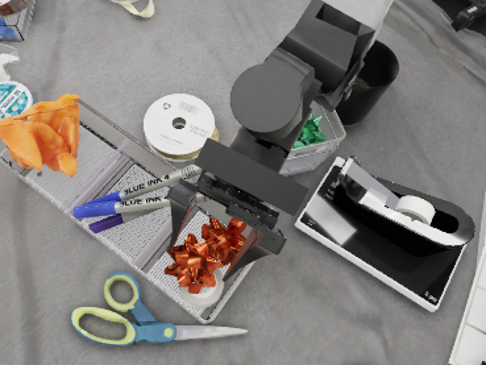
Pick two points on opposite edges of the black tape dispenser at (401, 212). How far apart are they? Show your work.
True size ≈ 7.0 cm
Edge pixels: (388, 240), (413, 189)
Size in pixels = √((413 − 388)² + (240 − 189)²) = 57 px
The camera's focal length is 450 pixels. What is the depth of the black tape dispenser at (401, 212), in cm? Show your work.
Distance = focal length × true size / size in pixels = 450 × 7.0 / 57 = 55.3 cm
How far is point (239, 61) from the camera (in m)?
0.710
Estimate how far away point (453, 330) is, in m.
0.541
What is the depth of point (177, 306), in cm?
54.6
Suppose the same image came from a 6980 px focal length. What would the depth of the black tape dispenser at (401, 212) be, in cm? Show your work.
Distance = focal length × true size / size in pixels = 6980 × 7.0 / 57 = 857.2 cm
